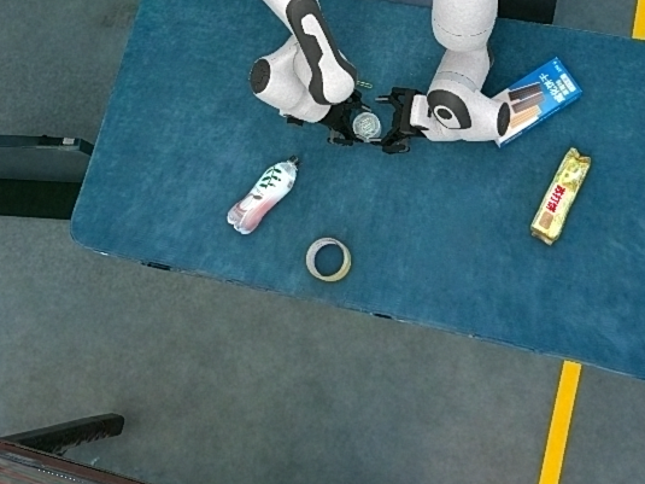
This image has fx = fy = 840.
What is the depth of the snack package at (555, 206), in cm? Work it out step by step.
Actual size ≈ 19.8 cm
Opposite edges: (541, 238), (580, 155)
Size in the image = sqrt((580 - 541)^2 + (238 - 155)^2) = 92 px
Distance = focal length * actual size / size in the image = 840 * 19.8 / 92 = 180.8 cm
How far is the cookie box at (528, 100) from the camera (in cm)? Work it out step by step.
Actual size ≈ 10.3 cm
Opposite edges: (516, 82), (542, 121)
Size in the image = sqrt((542 - 516)^2 + (121 - 82)^2) = 47 px
Distance = focal length * actual size / size in the image = 840 * 10.3 / 47 = 184.1 cm
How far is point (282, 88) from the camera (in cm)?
164.3
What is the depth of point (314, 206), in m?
1.906
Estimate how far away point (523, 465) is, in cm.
241.1
